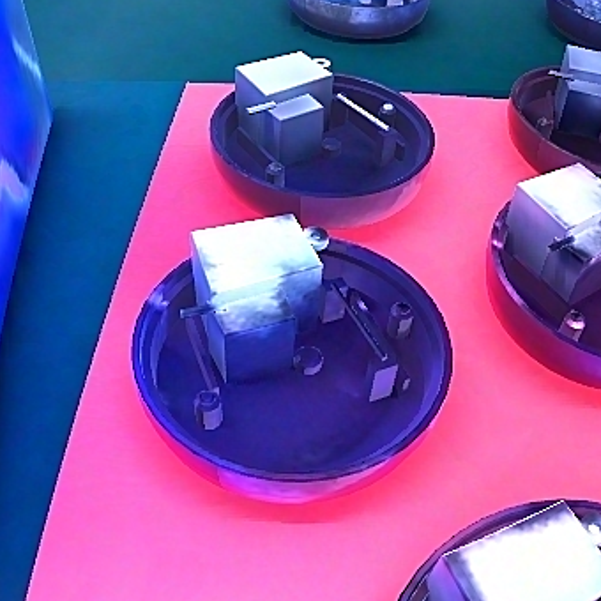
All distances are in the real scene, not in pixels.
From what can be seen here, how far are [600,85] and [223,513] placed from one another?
174 mm

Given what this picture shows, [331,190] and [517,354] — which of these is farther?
[331,190]

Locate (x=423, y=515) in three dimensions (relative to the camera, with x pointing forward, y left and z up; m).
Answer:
(0.133, -0.024, -0.043)

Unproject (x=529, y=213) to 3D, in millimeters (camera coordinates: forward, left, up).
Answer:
(162, -55, 20)

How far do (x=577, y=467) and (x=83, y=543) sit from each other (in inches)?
3.93

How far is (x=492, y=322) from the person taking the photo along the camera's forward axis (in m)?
0.17

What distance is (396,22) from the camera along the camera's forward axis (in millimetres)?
264

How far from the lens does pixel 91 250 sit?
0.18m

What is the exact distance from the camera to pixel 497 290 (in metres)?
0.16

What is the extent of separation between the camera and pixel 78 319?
0.17 m

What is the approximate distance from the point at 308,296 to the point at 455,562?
2.61 inches

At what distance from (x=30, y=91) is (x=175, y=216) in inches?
2.41

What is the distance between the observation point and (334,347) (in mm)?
153

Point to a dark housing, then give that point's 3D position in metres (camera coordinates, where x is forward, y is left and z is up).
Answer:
(357,145), at (0.205, -0.017, 0.046)

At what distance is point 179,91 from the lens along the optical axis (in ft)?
0.78

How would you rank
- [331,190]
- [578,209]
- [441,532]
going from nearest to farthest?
[441,532], [578,209], [331,190]

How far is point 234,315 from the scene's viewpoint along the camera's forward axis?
0.14 meters

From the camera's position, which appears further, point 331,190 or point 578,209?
point 331,190
